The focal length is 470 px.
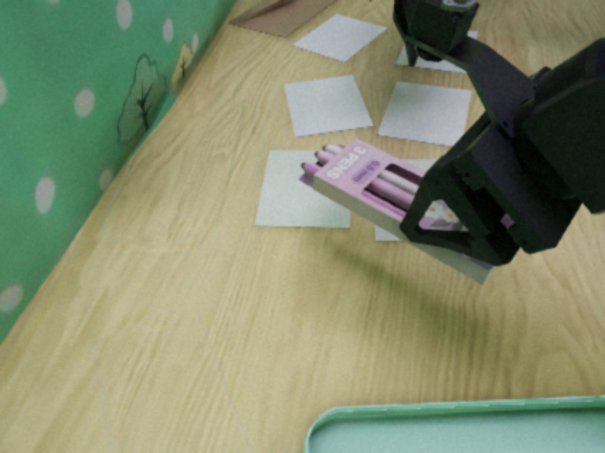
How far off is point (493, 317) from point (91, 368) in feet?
1.025

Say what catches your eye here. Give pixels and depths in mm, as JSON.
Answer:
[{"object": "pale pink pen", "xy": [407, 184], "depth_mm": 354}, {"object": "white card", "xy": [337, 36], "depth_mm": 670}]

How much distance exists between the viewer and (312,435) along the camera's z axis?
1.027 feet

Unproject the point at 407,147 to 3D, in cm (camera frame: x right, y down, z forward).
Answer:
(11.2, -8.4, 50.5)

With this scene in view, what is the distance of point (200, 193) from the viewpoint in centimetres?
47.6

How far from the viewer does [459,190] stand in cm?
24.7

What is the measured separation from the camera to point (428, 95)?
562mm

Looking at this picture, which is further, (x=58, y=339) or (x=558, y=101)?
(x=58, y=339)

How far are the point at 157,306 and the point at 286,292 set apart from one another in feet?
0.356

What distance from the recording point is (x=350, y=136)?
1.715 ft

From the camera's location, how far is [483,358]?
13.60 inches

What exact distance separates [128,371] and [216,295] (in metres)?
0.089

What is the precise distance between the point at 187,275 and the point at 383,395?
191 mm

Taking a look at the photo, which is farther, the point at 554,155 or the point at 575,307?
the point at 575,307

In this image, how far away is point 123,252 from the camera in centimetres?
43.0

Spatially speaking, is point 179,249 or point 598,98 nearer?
point 598,98

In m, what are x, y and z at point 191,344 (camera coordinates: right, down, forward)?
(-0.087, 0.093, 0.365)

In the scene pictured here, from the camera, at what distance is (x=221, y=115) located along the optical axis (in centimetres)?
56.3
